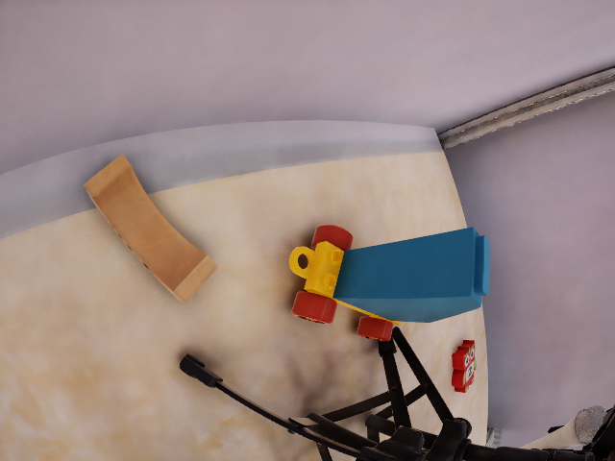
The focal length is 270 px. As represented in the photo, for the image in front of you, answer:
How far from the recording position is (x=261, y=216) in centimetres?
17.4

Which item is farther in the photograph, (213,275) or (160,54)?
(213,275)

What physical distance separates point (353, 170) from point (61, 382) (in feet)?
0.886

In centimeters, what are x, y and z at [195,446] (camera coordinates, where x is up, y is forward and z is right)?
(-13.3, 11.5, -6.9)

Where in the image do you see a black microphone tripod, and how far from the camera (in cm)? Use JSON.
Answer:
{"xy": [360, 446], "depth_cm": 11.2}

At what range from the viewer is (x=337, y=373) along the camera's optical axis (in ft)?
0.612

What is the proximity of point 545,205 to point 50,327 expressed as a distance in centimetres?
59.0

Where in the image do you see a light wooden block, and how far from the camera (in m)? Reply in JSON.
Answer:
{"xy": [129, 202], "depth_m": 0.114}

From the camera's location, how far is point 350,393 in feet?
0.623

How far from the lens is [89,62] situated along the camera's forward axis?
0.202 ft

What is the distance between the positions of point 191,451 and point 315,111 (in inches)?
10.33

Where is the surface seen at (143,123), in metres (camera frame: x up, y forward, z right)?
(0.061, 0.123, -0.093)

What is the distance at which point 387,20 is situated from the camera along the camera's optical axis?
0.100 m

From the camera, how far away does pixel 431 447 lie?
0.430ft

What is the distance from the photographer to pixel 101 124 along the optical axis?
102 mm

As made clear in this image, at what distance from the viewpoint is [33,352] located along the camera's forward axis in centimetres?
7.4

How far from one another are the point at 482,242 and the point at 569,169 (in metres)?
0.397

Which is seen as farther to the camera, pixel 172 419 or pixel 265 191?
pixel 265 191

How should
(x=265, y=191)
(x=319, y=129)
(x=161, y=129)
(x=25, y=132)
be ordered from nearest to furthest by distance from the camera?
(x=25, y=132) → (x=161, y=129) → (x=265, y=191) → (x=319, y=129)
